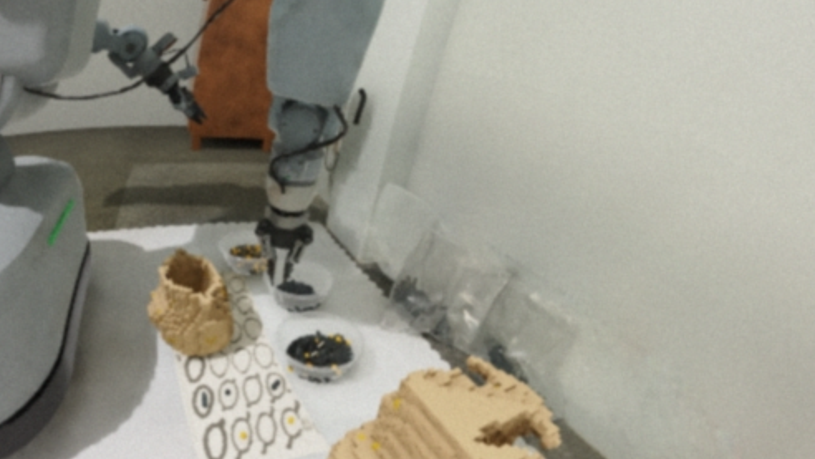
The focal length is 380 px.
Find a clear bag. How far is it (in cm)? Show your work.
Position in the image: (469, 327)
Endpoints: (452, 344), (491, 261)
Apparent size = sqrt((491 - 452)**2 + (344 - 261)**2) = 92 px
Actual size ~ 18.4 cm
Distance from the camera = focal length * actual size / apparent size = 380 * 18.4 / 92 = 76.0 cm
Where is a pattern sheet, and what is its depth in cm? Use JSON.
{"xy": [274, 444], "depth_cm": 43.8}
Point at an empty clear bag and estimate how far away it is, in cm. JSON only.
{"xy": [393, 214], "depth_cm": 87.4}
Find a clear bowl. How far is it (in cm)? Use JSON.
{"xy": [303, 320], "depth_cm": 62.7}
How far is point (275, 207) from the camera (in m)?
0.51
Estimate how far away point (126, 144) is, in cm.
138.3
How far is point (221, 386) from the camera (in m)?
0.49
